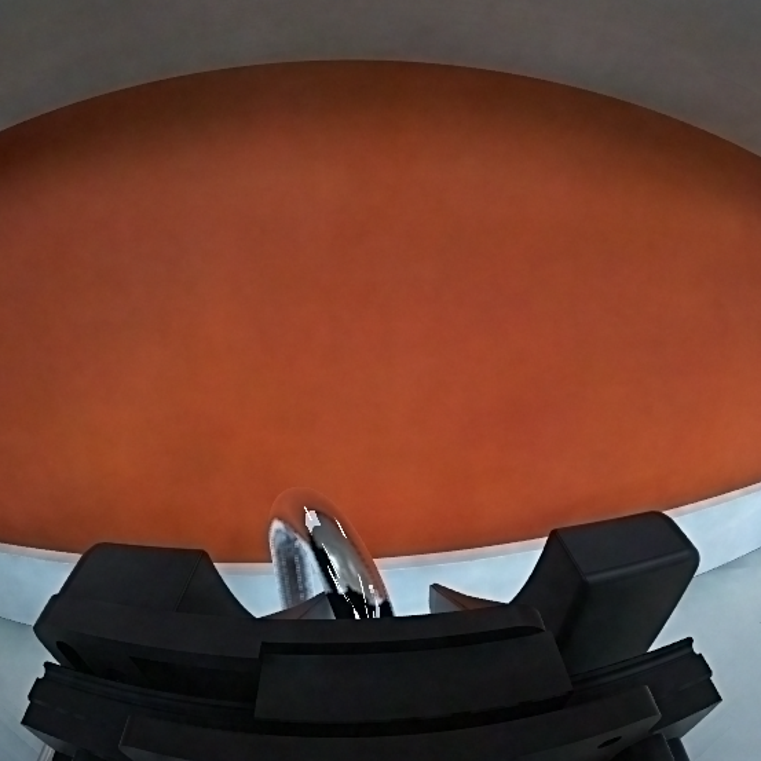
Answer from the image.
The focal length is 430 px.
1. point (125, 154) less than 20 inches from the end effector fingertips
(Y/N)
Y.
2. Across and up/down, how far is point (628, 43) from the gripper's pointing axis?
Right 6.1 inches and up 10.2 inches.
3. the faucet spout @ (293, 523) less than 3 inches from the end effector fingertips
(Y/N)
Y.
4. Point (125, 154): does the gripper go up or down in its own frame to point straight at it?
Up.
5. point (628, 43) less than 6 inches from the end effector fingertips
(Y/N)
N.
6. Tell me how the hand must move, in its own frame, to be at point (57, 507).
Left 10.9 inches, down 3.1 inches and forward 5.1 inches.
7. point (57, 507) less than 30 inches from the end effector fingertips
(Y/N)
Y.
